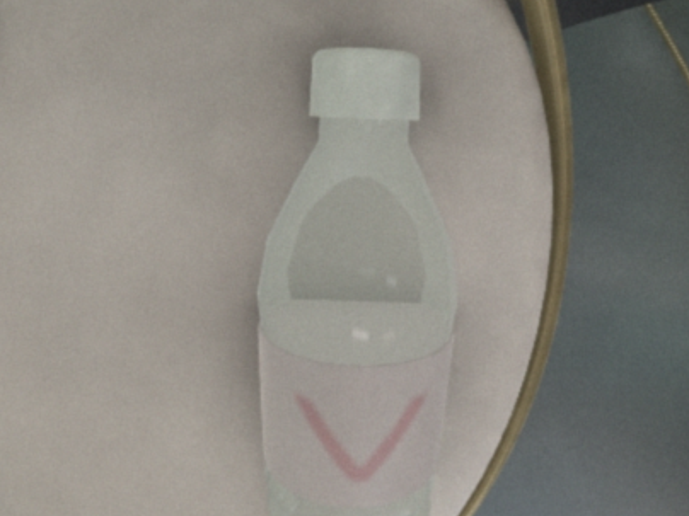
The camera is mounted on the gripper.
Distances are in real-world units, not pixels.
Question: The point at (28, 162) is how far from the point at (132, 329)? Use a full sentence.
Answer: Taking depth into account, the point at (132, 329) and the point at (28, 162) are 7.9 cm apart.

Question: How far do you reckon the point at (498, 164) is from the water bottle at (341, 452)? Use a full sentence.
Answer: distance from the point at (498, 164) to the water bottle at (341, 452) is roughly 11.2 cm

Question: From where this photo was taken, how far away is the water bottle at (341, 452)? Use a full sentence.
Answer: The water bottle at (341, 452) sits 16.2 cm from the camera.

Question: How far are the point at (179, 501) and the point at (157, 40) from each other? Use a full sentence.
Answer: The real-world distance between the point at (179, 501) and the point at (157, 40) is approximately 19.8 cm.

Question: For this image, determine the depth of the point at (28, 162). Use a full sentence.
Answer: The point at (28, 162) has a depth from the camera of 19.3 cm.

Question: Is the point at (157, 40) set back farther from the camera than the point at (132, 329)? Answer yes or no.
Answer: no

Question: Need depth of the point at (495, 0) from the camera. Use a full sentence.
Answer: In this image, the depth of the point at (495, 0) is roughly 18.0 cm.

